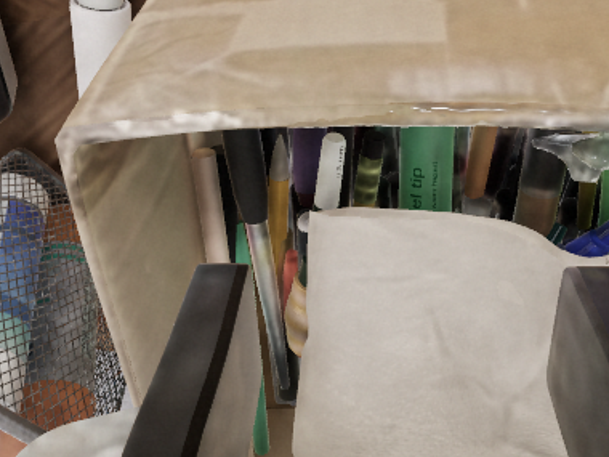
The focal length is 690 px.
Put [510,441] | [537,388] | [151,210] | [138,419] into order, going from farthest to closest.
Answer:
[510,441] > [537,388] > [151,210] > [138,419]

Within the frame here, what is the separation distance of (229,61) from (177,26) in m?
0.026

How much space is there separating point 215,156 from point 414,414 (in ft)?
0.377

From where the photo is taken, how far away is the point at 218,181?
0.217 meters

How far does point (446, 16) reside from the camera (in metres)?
0.156

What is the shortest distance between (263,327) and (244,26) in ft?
0.593

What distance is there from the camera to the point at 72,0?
0.717 feet

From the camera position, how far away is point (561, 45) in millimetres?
145

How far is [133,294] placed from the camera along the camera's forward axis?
0.177 metres

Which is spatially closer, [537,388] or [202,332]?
[202,332]

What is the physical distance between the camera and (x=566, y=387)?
0.088 m

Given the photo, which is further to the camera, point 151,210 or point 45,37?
point 45,37

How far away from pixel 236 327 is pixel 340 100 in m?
0.059

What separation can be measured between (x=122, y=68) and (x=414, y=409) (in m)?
0.155

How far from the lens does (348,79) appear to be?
0.440ft

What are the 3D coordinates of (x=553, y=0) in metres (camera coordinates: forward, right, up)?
(0.164, 0.061, 0.056)

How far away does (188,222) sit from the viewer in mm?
214

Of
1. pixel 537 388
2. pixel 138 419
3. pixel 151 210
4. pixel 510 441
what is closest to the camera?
pixel 138 419

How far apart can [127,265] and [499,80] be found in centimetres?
9.8

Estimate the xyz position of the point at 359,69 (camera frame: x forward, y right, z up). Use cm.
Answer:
(13.7, 1.1, 3.2)

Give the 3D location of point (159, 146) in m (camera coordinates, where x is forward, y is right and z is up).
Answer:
(0.187, -0.038, 0.022)

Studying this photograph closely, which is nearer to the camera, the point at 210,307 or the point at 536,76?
the point at 210,307

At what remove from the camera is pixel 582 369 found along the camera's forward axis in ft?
0.266
